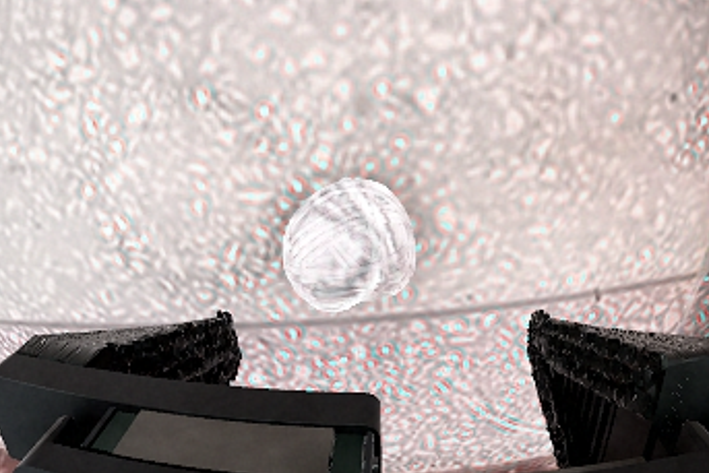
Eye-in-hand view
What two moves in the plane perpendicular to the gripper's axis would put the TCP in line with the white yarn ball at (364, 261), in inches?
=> Left by 0.4 in / down by 0.5 in.
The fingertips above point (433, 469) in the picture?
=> Yes.
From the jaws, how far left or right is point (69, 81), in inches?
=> Left by 7.8 in.
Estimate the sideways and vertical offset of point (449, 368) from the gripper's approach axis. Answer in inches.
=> Right by 1.8 in / down by 5.5 in.
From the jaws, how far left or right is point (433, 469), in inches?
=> Right by 1.6 in.
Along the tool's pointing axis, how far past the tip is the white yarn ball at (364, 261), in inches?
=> Approximately 3.9 in.
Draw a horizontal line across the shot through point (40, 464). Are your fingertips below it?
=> No.
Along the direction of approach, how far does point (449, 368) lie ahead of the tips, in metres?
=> Approximately 0.200 m.
